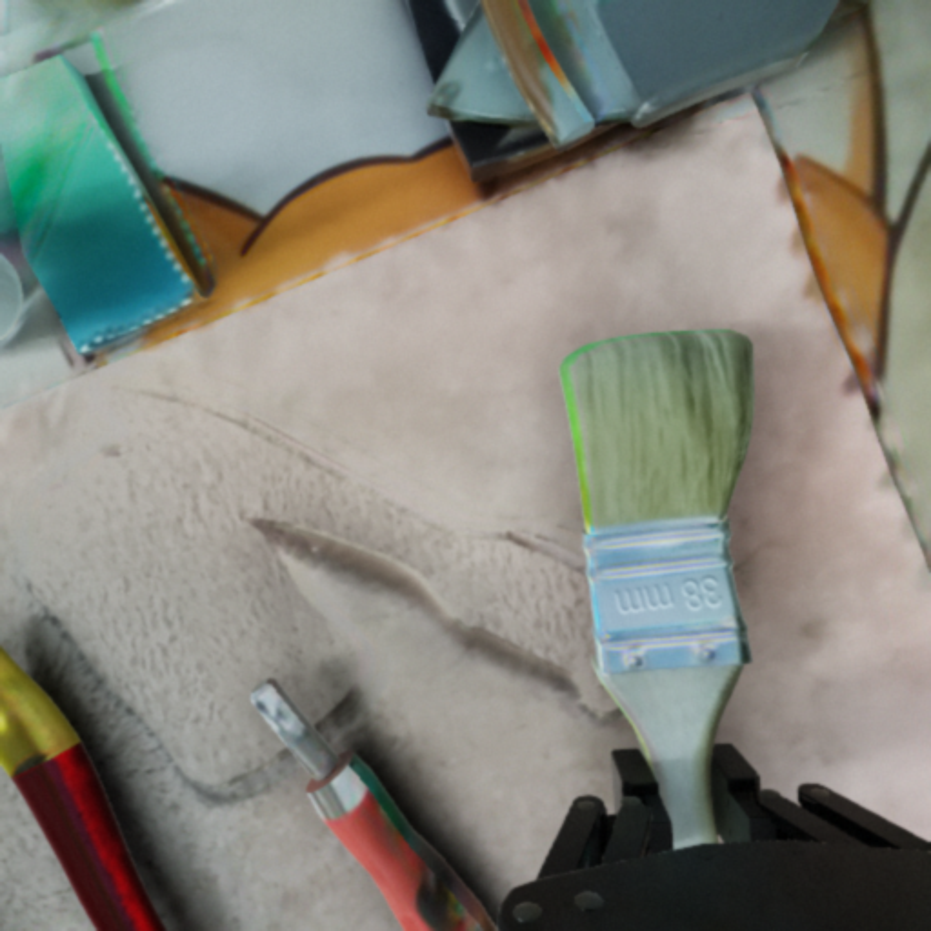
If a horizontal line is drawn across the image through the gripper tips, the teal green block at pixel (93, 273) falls above it.
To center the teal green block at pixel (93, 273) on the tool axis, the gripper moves 15.7 cm to the left and 13.3 cm up.
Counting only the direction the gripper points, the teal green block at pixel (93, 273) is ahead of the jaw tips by 1.5 cm.
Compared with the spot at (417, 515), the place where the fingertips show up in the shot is lower.
